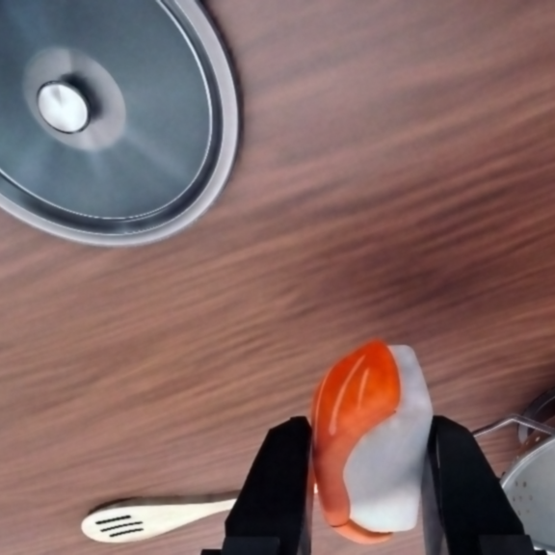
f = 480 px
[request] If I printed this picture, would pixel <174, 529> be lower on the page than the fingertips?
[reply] Yes.
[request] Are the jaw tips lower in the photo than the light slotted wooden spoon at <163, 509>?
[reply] No.
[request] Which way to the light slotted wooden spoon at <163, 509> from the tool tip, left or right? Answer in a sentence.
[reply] Relative to the gripper, the light slotted wooden spoon at <163, 509> is on the left.
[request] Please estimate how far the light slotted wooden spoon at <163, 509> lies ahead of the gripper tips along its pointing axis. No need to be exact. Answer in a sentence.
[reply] The gripper's remaining advance to be level with the light slotted wooden spoon at <163, 509> is 6 cm.
